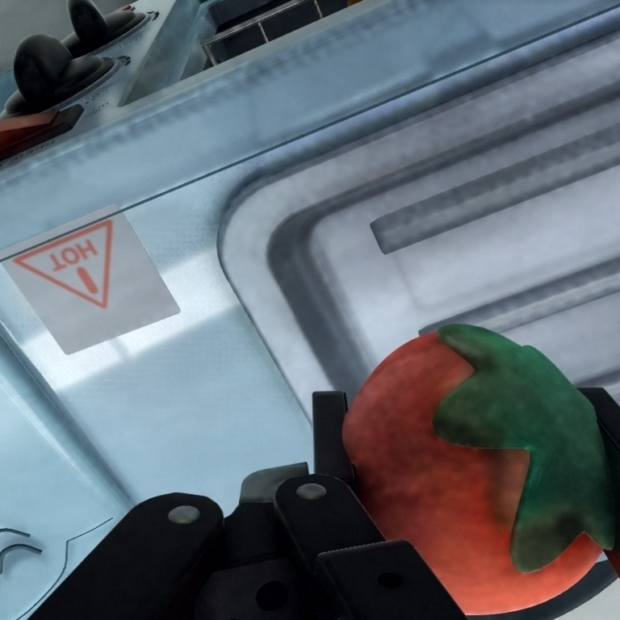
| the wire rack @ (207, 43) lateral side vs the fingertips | left |
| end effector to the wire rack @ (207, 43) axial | 0.14 m |
